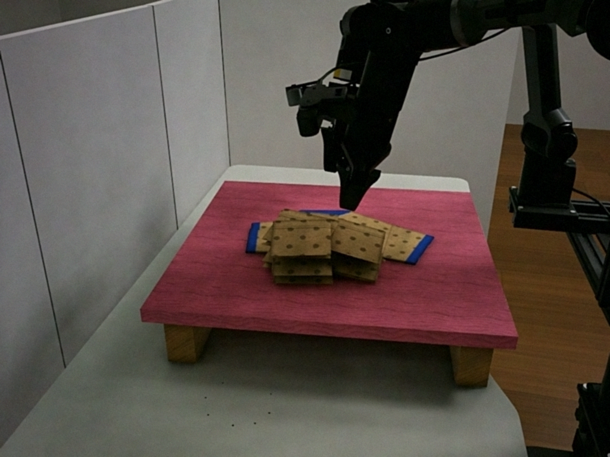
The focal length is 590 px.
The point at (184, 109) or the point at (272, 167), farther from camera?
the point at (272, 167)
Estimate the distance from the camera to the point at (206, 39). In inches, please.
approximately 51.2 in
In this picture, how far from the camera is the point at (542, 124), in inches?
approximately 41.9 in
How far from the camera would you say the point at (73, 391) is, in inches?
approximately 29.8 in
